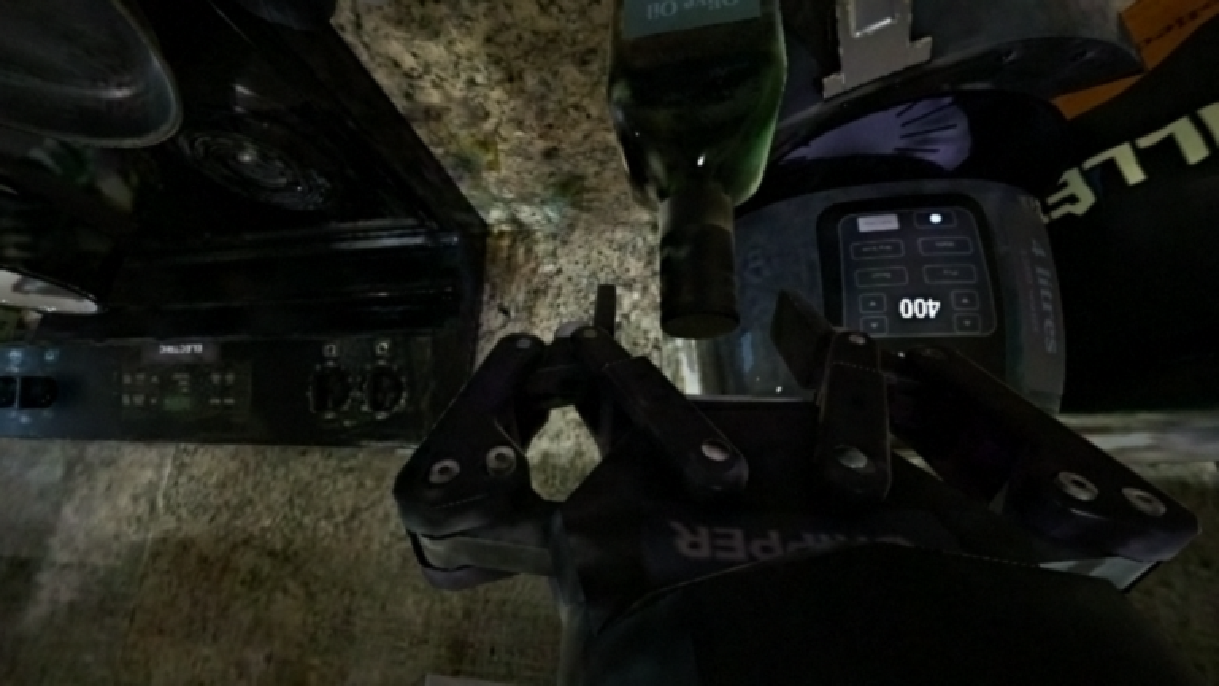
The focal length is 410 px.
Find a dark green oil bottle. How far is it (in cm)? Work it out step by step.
Position in the image: (672, 153)
Edges: (611, 120), (776, 120)
Size in the image = 776 − 611 = 165 px
Real size ≈ 6.5 cm
Distance = focal length × real size ÷ size in the image = 410 × 6.5 ÷ 165 = 16.2 cm
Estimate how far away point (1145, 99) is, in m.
0.302
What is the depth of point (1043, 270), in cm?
25.9
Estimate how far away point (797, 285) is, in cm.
27.6
